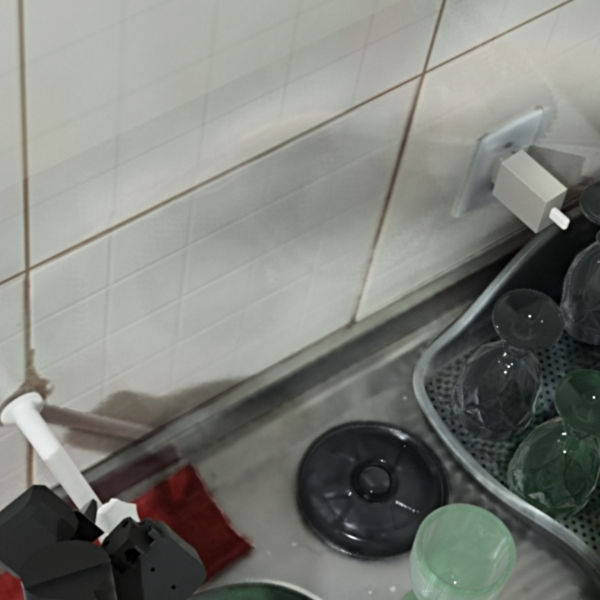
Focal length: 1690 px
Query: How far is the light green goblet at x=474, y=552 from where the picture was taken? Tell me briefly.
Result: Approximately 1.45 meters.
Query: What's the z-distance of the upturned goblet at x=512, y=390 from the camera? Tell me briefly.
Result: Somewhere near 1.57 meters.
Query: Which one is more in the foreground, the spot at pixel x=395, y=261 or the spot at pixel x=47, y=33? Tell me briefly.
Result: The spot at pixel x=47, y=33 is closer.
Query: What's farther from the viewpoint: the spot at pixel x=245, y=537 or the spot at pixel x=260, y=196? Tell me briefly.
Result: I'd go with the spot at pixel x=245, y=537.
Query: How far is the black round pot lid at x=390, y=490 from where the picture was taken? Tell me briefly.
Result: 1.58 meters from the camera.
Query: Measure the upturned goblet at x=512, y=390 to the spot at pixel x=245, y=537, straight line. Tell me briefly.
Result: 0.28 meters
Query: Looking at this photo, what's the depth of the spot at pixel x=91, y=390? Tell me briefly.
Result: Looks like 1.39 meters.
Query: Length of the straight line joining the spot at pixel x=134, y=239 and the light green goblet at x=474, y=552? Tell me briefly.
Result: ~0.43 meters
